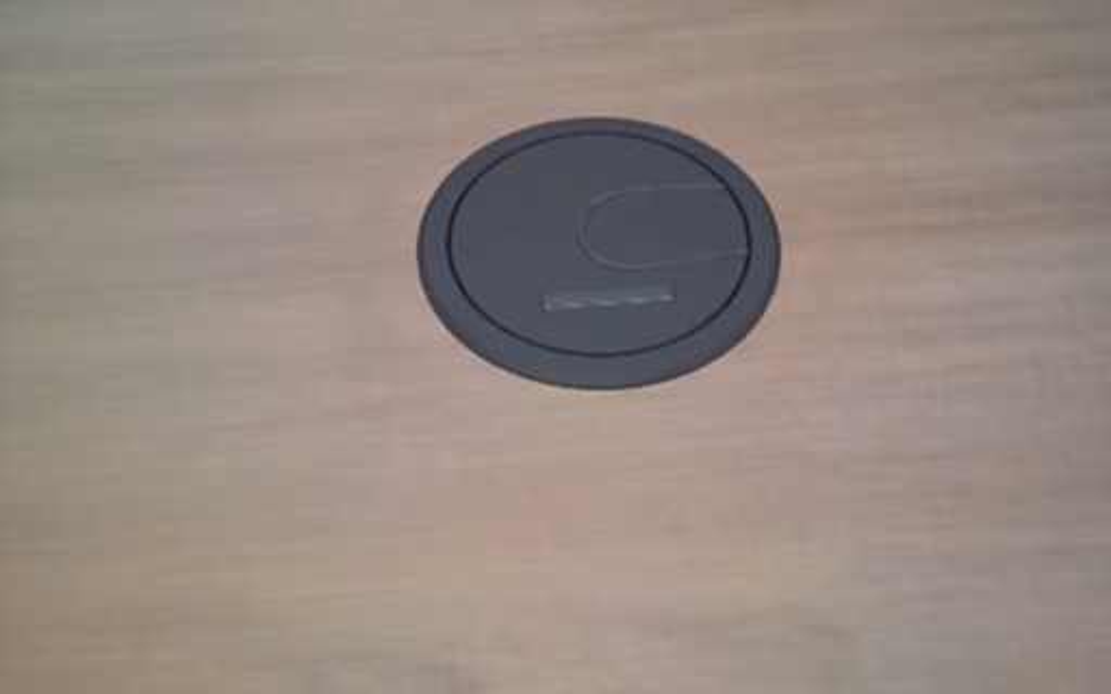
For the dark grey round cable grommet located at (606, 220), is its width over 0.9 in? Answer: yes
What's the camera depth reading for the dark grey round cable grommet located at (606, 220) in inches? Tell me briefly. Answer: 13.9 in or so.
